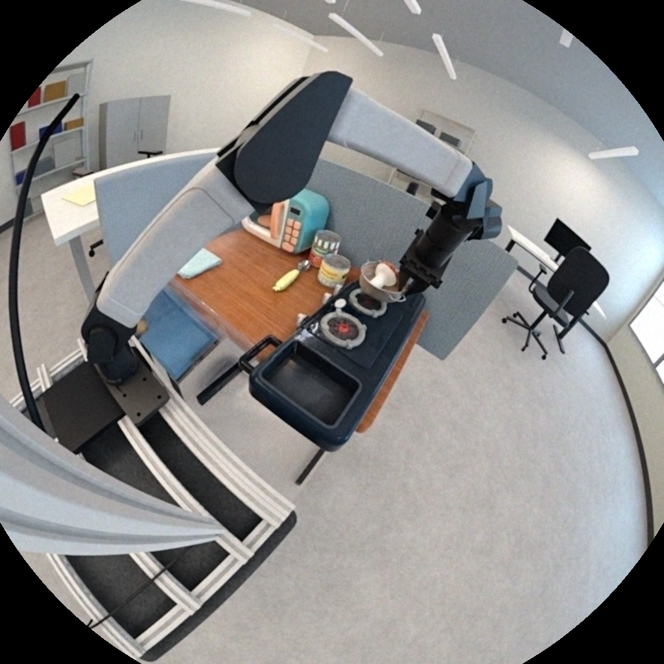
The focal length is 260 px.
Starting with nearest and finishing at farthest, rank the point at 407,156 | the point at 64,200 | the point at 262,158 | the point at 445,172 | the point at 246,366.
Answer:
the point at 262,158 → the point at 407,156 → the point at 445,172 → the point at 246,366 → the point at 64,200

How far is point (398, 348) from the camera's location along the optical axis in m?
0.475

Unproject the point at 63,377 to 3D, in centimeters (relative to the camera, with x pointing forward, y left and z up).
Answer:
(26.3, 43.3, -7.4)

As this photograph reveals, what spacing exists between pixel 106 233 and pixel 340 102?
1.936ft

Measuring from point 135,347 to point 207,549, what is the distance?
1.085 ft

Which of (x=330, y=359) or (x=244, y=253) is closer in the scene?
(x=330, y=359)

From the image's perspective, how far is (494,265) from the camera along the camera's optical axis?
520mm

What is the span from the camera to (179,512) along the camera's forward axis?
0.110m

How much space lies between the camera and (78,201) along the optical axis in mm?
575

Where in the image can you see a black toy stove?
(348, 362)

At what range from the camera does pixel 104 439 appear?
0.277 meters

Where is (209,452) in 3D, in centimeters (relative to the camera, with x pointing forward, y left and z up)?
(29.8, 16.3, -16.0)

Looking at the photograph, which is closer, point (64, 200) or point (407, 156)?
point (407, 156)

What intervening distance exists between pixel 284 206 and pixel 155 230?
18.51 inches

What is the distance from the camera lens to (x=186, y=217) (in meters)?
0.191

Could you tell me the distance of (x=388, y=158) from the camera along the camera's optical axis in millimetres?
215

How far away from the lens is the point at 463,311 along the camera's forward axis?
62.3 centimetres

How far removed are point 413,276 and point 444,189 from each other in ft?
0.600
